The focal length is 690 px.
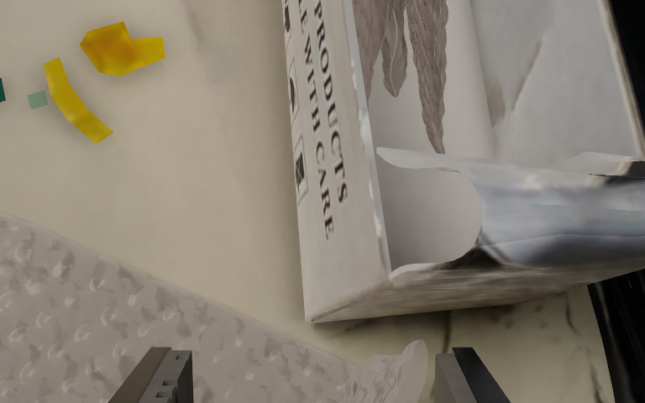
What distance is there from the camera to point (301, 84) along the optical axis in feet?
0.790

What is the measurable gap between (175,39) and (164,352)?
194 mm

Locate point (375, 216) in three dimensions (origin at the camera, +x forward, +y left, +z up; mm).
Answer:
(183, -14, -4)

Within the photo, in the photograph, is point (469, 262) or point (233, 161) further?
point (233, 161)

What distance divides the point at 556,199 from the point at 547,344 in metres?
0.177

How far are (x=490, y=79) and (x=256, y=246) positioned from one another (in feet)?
0.428

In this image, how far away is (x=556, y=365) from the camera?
0.291m

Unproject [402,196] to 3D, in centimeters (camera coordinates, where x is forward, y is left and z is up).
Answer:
(29.0, -3.4, 0.2)

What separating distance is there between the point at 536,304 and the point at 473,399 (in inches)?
8.16

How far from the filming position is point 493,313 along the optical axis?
0.949 feet

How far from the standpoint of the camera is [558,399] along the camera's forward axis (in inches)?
11.30

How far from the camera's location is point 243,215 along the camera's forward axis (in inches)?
10.73

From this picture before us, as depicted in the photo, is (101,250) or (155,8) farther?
(155,8)

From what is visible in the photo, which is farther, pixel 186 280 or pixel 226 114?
pixel 226 114

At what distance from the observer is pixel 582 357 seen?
0.968 feet

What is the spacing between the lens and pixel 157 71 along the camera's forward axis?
279 millimetres

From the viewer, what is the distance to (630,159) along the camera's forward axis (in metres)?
0.201
